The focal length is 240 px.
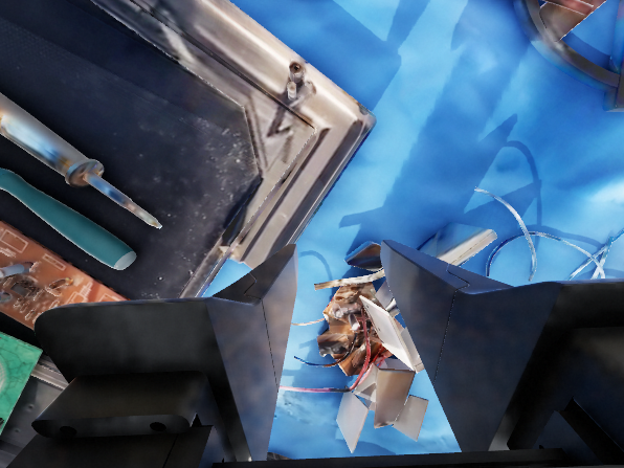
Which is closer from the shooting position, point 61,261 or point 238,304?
point 238,304

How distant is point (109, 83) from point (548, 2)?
0.282 m

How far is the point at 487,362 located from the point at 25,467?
0.082 meters

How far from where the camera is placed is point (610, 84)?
0.161 meters

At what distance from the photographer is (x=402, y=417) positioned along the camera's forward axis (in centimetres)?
18.3

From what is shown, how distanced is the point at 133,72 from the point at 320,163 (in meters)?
0.124

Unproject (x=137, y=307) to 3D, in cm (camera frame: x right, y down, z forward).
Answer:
(-2.6, 1.1, 3.7)

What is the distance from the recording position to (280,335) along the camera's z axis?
0.076 meters

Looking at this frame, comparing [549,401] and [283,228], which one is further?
[283,228]

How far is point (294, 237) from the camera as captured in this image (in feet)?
0.501

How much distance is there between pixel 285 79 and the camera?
0.482 ft

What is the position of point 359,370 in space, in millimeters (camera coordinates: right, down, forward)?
(39, 109, 189)

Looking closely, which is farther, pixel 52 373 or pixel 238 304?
pixel 52 373

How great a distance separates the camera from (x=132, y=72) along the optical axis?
0.143 m

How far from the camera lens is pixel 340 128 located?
0.506ft

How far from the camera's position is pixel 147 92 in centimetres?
14.5

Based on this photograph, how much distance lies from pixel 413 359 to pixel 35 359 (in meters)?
0.248

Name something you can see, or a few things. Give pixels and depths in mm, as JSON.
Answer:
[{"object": "soldering iron", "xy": [34, 138], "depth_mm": 130}]
